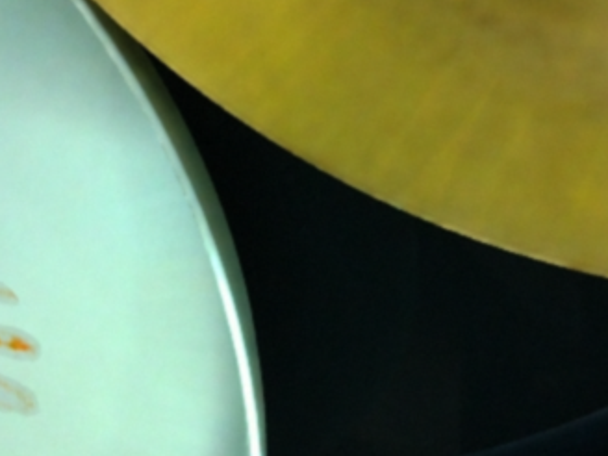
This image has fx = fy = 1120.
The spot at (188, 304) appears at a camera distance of 15.4 centimetres.
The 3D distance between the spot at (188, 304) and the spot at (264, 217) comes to 1.6 centimetres.
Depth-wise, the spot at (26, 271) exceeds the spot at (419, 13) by 4.1 centimetres.
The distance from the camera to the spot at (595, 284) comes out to 14.0 centimetres.
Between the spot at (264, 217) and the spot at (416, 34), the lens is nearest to the spot at (416, 34).
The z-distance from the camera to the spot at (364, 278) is 15.4 centimetres.
